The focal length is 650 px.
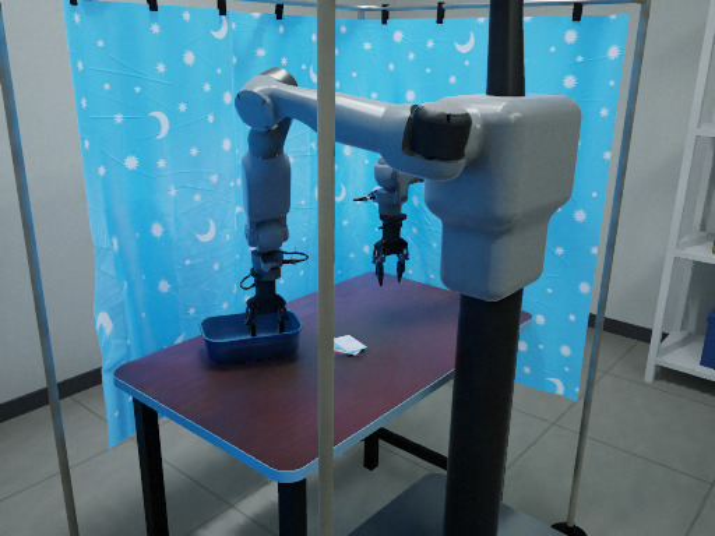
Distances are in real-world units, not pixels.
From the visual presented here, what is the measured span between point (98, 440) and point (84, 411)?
25.4 centimetres

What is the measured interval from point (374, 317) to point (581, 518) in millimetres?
1023

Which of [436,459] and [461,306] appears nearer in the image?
[461,306]

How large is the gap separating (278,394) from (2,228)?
164.5cm

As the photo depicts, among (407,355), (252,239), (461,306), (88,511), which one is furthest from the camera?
(88,511)

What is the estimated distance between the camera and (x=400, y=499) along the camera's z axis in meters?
1.821

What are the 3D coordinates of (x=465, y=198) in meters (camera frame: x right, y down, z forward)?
(0.196, -0.125, 1.168)

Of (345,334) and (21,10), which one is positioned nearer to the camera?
(345,334)

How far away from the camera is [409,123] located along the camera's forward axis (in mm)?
1086

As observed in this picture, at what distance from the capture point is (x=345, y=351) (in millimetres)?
1583

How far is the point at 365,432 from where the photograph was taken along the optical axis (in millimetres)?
1284

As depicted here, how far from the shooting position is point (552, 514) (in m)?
2.146

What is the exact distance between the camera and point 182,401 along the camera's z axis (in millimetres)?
1365

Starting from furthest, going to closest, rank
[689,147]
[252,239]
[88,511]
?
[689,147] > [88,511] > [252,239]

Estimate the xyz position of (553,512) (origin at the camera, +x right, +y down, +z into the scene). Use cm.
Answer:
(65.3, 81.6, 215.2)

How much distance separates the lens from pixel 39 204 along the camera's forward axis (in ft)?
8.368

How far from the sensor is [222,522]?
6.832ft

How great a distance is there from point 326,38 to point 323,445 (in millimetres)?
547

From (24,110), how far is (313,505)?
1794mm

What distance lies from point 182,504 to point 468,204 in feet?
5.116

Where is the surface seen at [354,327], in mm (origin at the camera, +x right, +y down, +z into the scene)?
(-9, 160, 1746)

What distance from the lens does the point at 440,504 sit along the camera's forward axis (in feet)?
5.911
